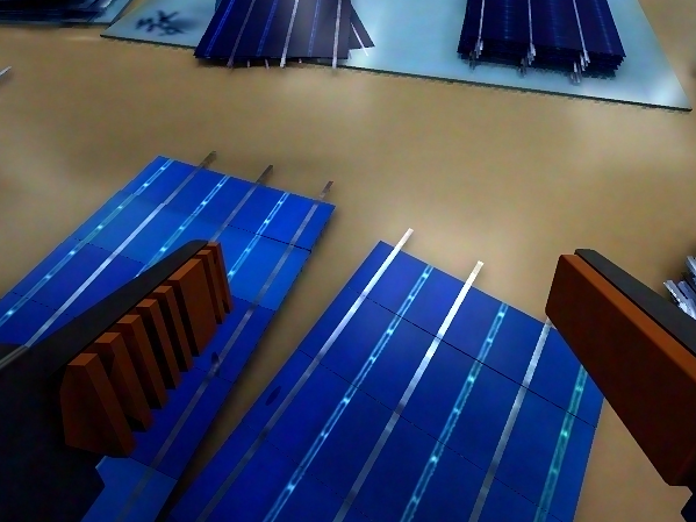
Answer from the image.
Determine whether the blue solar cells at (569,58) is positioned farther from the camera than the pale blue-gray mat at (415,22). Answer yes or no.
No
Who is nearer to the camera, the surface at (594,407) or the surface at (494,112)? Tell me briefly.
The surface at (594,407), it seems.
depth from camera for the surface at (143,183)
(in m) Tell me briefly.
I'd estimate 0.197 m.
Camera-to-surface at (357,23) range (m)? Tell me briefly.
The depth is 0.291 m.
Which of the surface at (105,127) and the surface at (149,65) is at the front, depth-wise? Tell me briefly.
The surface at (105,127), by the look of it.
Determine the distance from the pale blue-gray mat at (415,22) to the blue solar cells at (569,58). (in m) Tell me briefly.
roughly 0.125 m
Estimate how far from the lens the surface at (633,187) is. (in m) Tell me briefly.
Looks like 0.185 m.
